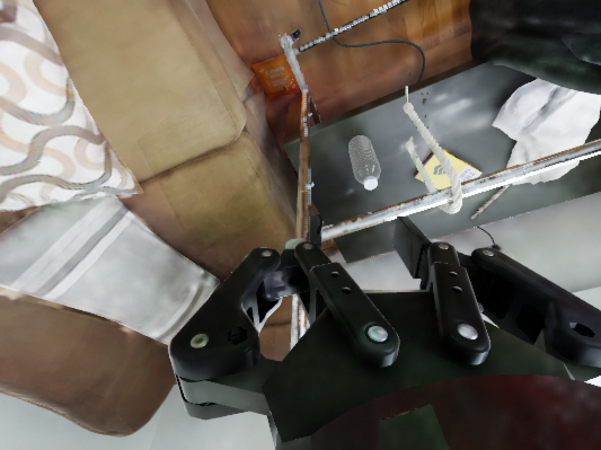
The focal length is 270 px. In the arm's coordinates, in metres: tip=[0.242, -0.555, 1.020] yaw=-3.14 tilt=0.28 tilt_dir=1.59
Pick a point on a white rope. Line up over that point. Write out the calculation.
White rope: pixel (445, 206)
Where the gripper would land: (316, 30)
Error right in the image ≈ 0.169 m
Error up in the image ≈ -0.116 m
Image right, in the arm's axes = (cos(yaw), sin(yaw)) = (cos(-3.14), sin(-3.14)) = (-1.000, -0.002)
Image up, in the arm's axes = (-sin(yaw), cos(yaw)) = (0.002, -1.000)
Move = error right * image right + error up * image up = 0.169 * (-1.000, -0.002) + (-0.116) * (0.002, -1.000) = (-0.169, 0.116) m
Target = tip + move = (0.242, -0.555) + (-0.169, 0.116) = (0.073, -0.439) m
Length of the move = sqrt((-0.169)^2 + 0.116^2) = 0.205 m
Lined up before the move (within 0.02 m)? 0.205 >= 0.02, so no
